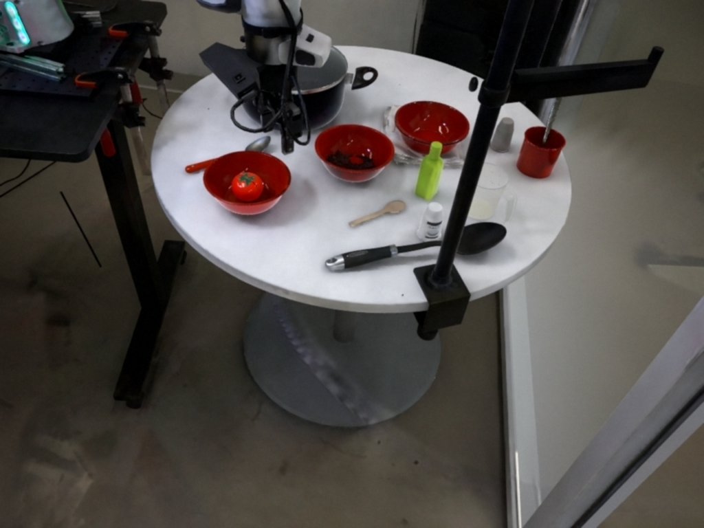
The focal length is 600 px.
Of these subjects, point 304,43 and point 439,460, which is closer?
point 304,43

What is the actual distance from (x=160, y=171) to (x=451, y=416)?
1.04 m

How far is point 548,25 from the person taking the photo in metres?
1.63

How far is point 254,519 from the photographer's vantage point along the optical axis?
1.46 meters

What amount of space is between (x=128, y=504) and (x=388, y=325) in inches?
34.33

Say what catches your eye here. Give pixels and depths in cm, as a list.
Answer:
- red bowl (436,126): 135.9 cm
- wooden spoon (398,203): 118.5 cm
- black pot (320,112): 129.6 cm
- red mug (541,166): 126.0 cm
- black serving spoon (346,257): 104.5 cm

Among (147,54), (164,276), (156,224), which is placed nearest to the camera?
(164,276)

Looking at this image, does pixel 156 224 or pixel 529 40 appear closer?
pixel 529 40

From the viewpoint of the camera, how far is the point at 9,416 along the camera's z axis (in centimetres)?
158.9

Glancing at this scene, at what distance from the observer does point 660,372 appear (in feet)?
2.84

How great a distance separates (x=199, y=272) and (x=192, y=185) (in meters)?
0.86

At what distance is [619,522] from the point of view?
5.006 feet

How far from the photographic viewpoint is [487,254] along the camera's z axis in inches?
43.82

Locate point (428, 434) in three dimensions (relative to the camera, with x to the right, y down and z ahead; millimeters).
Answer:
(212, 472, 1654)

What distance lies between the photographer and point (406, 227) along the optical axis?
114.5cm

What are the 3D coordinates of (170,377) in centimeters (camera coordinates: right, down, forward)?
(-52.2, 32.4, 171.2)

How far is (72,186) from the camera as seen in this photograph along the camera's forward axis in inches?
88.04

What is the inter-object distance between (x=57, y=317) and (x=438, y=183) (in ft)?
4.20
